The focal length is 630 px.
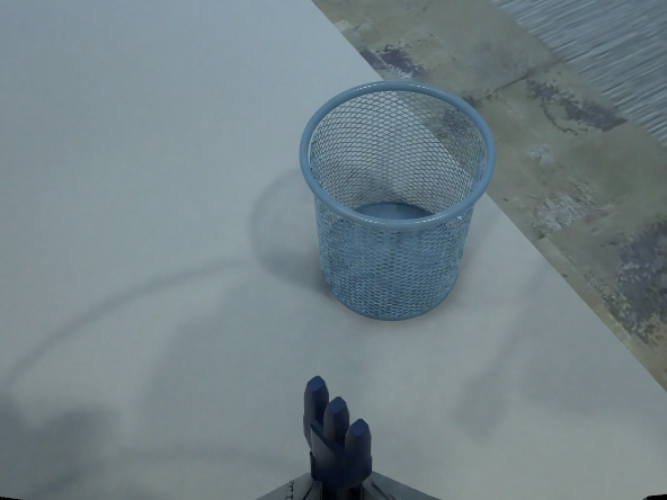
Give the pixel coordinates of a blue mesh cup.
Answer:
(412, 228)

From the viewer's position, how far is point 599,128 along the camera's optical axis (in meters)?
1.829

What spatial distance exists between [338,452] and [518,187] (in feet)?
5.688

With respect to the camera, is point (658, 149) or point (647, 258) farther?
point (658, 149)

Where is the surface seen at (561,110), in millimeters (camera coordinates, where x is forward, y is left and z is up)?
(1875, -684, 417)

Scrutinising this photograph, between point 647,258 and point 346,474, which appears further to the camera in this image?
point 647,258

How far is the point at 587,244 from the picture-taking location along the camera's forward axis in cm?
160.9

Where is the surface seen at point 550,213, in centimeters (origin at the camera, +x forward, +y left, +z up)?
(166.9, -57.9, 9.8)

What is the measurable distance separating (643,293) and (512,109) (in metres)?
0.676

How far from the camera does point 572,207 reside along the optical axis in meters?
1.676

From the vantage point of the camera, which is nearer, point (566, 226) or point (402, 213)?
point (402, 213)

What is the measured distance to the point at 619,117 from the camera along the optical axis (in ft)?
6.071

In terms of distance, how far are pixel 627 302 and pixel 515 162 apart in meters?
0.494

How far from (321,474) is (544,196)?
1.724 metres

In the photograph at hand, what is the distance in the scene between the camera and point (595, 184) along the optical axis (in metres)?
1.717

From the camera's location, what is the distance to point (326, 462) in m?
0.080

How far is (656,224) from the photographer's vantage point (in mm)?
1636

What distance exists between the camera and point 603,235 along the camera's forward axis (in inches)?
63.89
